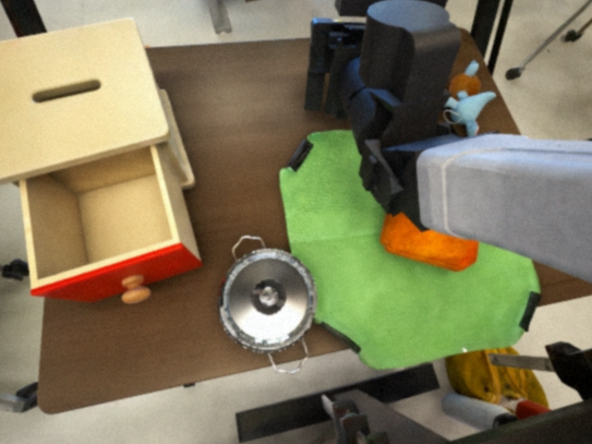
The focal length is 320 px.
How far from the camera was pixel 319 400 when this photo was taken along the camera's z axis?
90.2 cm

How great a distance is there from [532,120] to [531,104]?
0.096 m

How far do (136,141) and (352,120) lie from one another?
7.66 inches

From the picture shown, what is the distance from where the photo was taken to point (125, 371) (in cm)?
31.2

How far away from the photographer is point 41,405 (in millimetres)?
297

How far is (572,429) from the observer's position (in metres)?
0.260

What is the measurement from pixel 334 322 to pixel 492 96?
36.7 centimetres

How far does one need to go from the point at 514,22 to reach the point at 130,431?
7.864ft

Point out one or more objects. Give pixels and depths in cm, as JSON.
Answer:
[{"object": "wooden chest", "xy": [101, 236], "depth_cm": 34.1}, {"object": "silver cookware", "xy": [250, 301], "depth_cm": 31.3}]

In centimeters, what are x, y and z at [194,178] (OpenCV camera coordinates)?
(-12.5, -5.3, 38.8)

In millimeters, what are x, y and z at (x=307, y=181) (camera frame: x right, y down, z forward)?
(15, -51, 399)

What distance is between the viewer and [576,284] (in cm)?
38.5

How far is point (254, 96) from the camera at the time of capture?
44.2 cm

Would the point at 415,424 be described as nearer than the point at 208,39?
Yes

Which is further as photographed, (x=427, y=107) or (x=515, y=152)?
(x=427, y=107)

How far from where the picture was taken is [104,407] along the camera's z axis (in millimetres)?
883

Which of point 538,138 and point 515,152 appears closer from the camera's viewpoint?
point 515,152

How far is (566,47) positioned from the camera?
1.605 m
